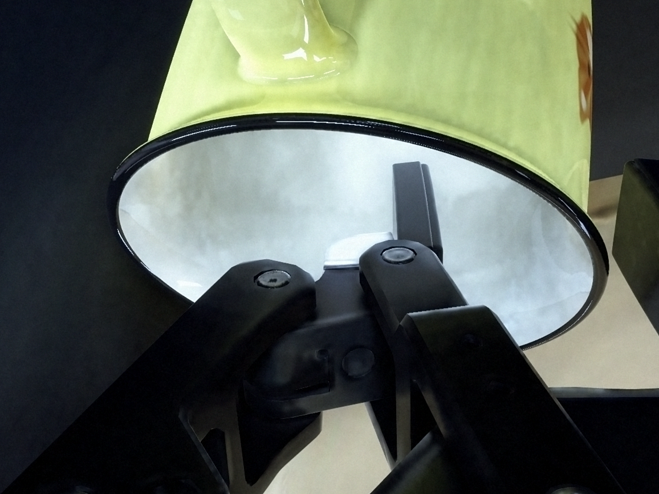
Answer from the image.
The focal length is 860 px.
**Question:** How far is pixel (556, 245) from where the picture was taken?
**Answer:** 17.2 cm.

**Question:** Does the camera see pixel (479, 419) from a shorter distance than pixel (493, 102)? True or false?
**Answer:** True.

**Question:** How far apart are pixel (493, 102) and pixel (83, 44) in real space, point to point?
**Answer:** 12.7 cm.

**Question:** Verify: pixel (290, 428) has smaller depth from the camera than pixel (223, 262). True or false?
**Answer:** True.

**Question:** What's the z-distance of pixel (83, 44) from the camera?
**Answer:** 22.3 cm.

